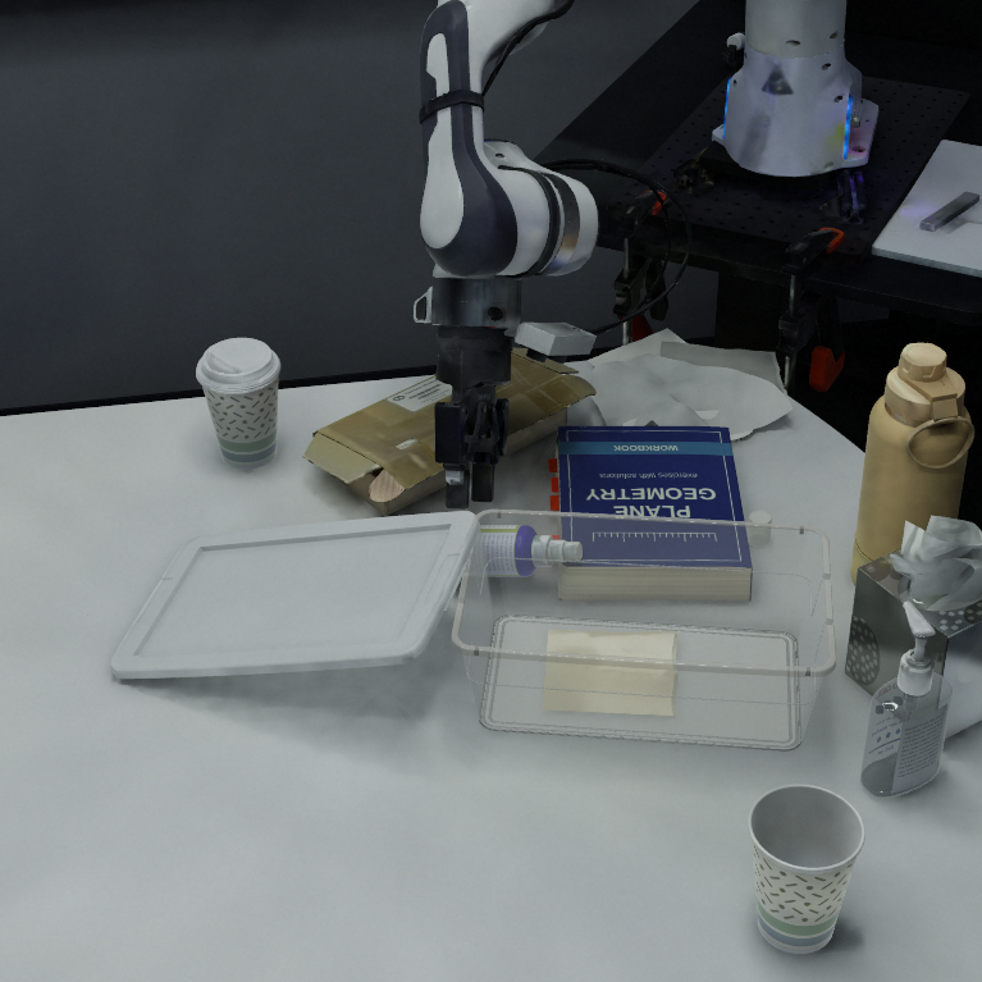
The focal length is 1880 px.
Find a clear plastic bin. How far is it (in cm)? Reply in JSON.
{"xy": [729, 578], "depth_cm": 176.7}
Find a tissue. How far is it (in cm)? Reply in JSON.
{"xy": [941, 548], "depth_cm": 159.1}
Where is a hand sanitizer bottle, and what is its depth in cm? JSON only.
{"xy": [916, 730], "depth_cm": 156.1}
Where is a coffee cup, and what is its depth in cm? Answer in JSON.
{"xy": [247, 433], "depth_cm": 200.2}
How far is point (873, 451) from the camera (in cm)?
173.5
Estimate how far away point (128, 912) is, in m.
1.540
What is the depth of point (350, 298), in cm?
324.2
